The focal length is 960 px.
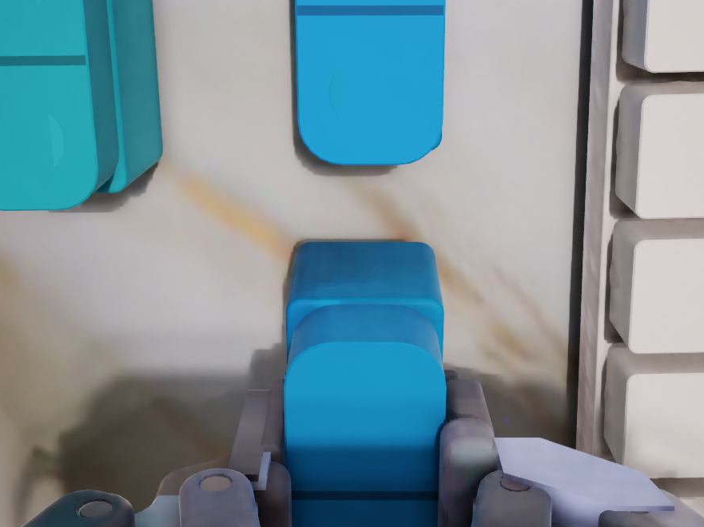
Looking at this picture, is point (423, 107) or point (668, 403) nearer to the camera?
point (423, 107)

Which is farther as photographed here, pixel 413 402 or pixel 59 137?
pixel 59 137

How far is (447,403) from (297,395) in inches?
1.20

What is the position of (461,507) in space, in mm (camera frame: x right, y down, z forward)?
(19, 42, 164)

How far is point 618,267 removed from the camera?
22.7cm

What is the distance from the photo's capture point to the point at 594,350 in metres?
0.24

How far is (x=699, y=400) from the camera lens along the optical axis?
222mm

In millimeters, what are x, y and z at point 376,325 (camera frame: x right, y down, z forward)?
(5, 11, 176)

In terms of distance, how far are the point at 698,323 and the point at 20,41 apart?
0.515ft

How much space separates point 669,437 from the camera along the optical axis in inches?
8.85

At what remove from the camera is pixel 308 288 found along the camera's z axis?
192 millimetres

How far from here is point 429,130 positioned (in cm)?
19.2

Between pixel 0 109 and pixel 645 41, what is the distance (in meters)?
0.13

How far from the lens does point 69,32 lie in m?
0.19

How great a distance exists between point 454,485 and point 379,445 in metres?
0.02

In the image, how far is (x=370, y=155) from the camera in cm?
19.4
